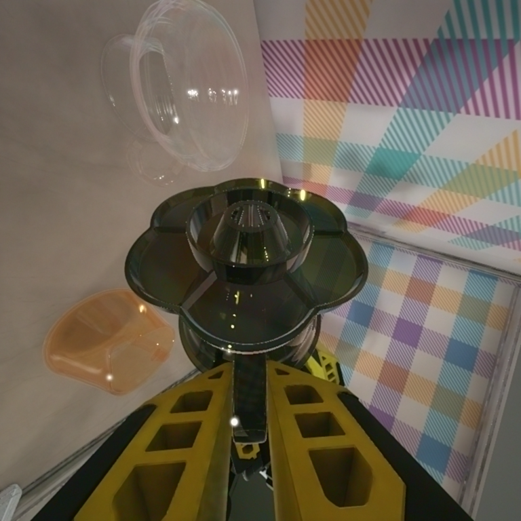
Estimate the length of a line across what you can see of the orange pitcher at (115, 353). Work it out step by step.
Physical size ≈ 11.3 cm
Endpoints: (70, 308), (145, 382)
Apparent size = √((145 - 70)² + (382 - 308)²) = 105 px
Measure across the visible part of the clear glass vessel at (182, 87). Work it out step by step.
Physical size ≈ 12.4 cm
Endpoints: (114, 109), (245, 67)
Apparent size = √((245 - 114)² + (109 - 67)²) = 138 px
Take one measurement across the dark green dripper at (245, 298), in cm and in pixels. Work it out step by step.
Physical size ≈ 11.8 cm
Endpoints: (143, 232), (316, 343)
Apparent size = √((316 - 143)² + (343 - 232)²) = 206 px
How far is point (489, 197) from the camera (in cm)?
39.6
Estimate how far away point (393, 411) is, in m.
0.646
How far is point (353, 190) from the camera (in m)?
0.560
